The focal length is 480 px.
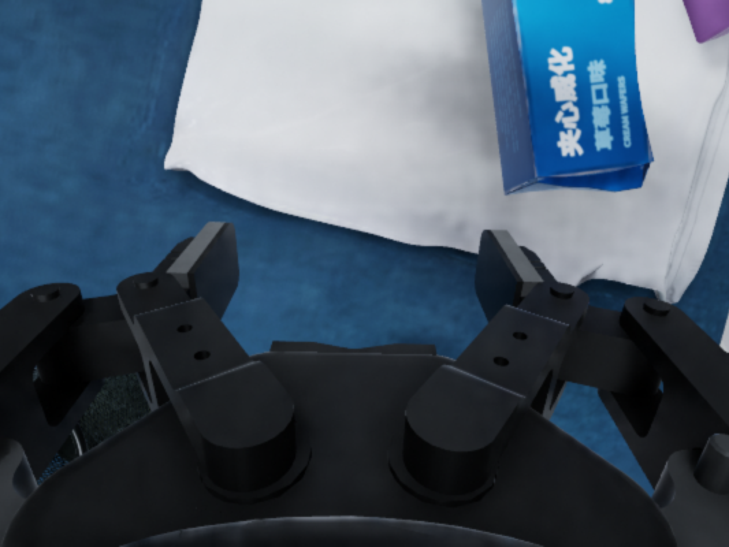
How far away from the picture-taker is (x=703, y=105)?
330mm

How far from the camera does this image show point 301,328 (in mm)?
343

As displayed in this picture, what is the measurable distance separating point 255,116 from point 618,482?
1.006 feet

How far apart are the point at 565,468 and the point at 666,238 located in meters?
0.326

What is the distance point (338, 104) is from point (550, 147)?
16.1cm

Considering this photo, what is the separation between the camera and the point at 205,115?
1.042ft

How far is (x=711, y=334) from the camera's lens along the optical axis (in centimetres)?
34.9

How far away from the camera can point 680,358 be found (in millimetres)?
86

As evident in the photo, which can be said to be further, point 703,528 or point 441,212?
point 441,212

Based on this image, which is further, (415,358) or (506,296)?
(506,296)

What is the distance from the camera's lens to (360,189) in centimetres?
32.5

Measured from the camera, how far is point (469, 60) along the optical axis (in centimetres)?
31.9

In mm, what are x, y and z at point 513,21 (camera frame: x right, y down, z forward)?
(63, -107, 201)

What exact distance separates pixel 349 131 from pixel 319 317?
5.13 inches

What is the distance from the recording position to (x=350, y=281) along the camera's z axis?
34.2cm

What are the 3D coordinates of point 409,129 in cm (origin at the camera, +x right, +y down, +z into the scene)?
(3.1, -9.7, 32.2)

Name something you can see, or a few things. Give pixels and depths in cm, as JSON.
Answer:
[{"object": "blue box", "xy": [597, 110], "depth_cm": 20.2}]

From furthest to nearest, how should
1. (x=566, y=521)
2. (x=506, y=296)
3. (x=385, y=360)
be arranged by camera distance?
(x=506, y=296)
(x=385, y=360)
(x=566, y=521)
